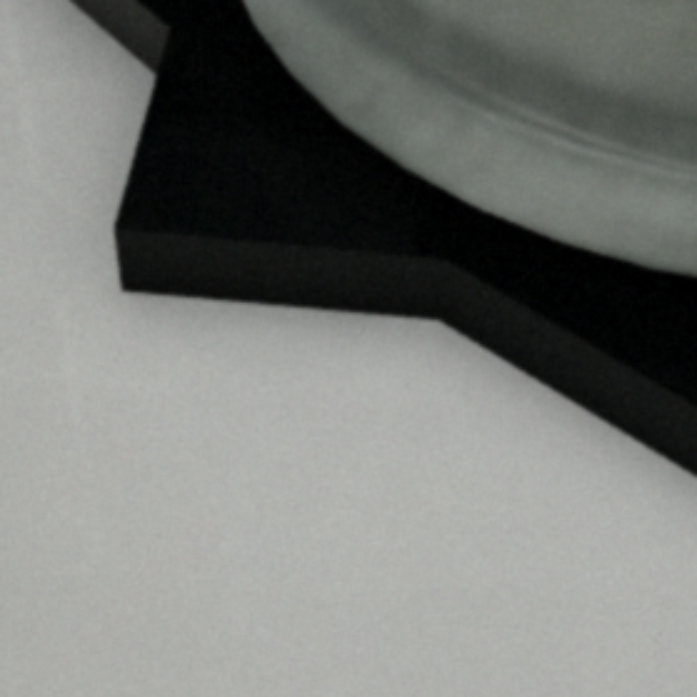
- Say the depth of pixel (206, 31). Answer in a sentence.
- The scene depth at pixel (206, 31) is 0.155 m.
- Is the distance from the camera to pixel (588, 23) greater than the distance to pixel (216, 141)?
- No.
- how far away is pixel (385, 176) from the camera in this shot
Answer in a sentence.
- The z-distance from the camera to pixel (385, 176) is 0.141 m.
